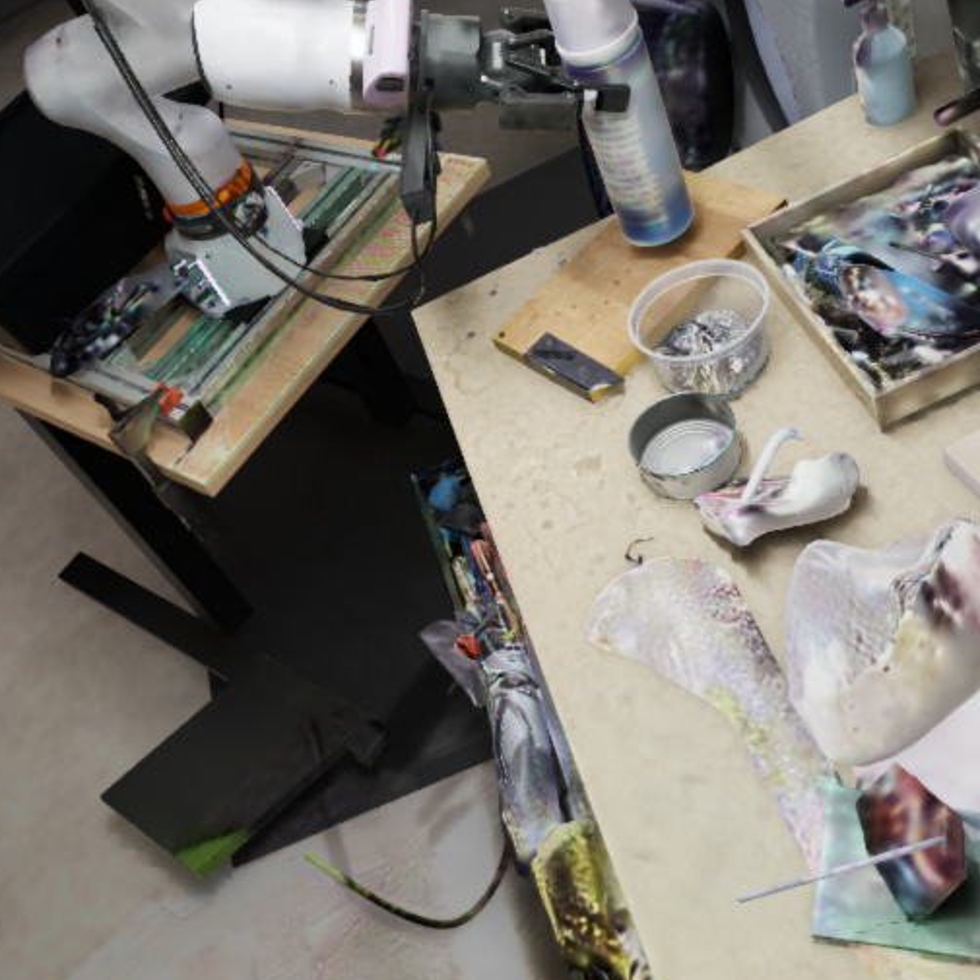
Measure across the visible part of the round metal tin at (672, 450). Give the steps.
Actual size ≈ 8.9 cm
Edge pixels: (638, 468), (735, 420)
Size in pixels = √((735 − 638)² + (468 − 420)²) = 108 px
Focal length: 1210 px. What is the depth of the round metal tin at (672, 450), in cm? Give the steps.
Depth = focal length × actual size / size in pixels = 1210 × 8.9 / 108 = 99.7 cm
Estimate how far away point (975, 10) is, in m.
1.032
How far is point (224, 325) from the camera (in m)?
1.604
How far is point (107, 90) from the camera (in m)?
1.367
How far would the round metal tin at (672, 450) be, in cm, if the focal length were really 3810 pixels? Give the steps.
Depth = focal length × actual size / size in pixels = 3810 × 8.9 / 108 = 314.0 cm
